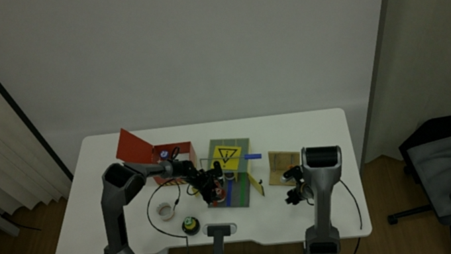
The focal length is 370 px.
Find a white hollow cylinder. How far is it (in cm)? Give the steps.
Position in the image: (165, 213)
Endpoints: (160, 203), (171, 220)
Size in pixels = sqrt((171 - 160)**2 + (220 - 203)**2) = 20 px
Physical size ~ 7.8 cm
Depth = focal length * physical size / size in pixels = 370 * 7.8 / 20 = 144.3 cm
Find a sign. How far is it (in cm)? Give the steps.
Position in the image: (219, 153)
Endpoints: (213, 151), (241, 151)
Size in pixels = 241 - 213 = 28 px
Physical size ~ 11.0 cm
Depth = focal length * physical size / size in pixels = 370 * 11.0 / 28 = 145.4 cm
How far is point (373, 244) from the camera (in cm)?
202.8
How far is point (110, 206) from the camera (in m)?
0.97
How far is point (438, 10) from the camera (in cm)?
143.4
